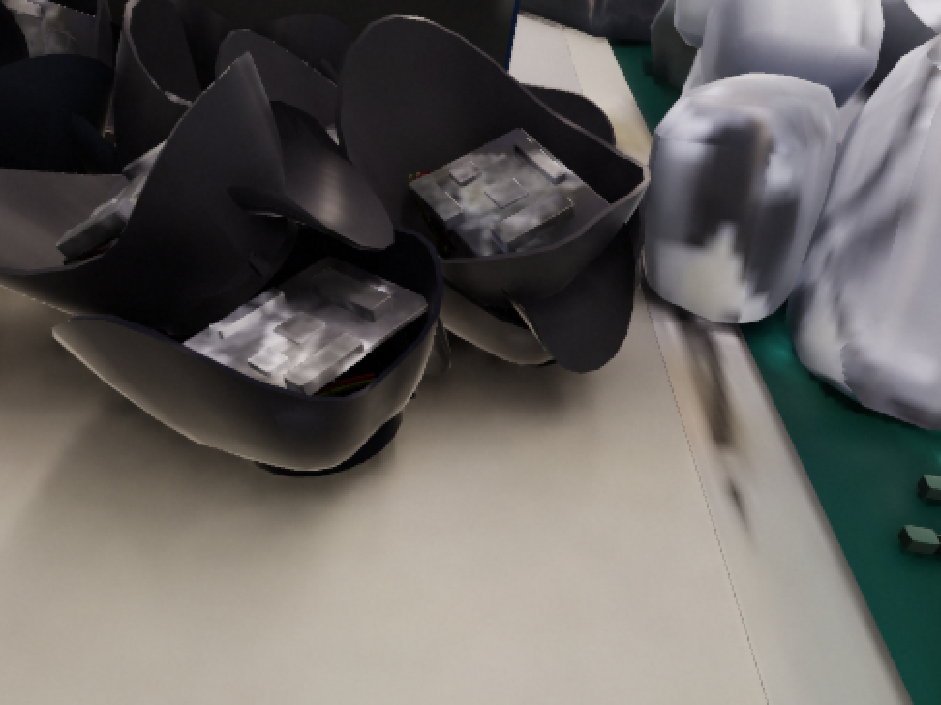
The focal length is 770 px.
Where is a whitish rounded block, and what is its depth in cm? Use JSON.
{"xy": [715, 246], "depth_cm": 30.9}
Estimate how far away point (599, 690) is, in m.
0.18
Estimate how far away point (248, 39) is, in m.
0.29
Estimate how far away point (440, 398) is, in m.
0.25
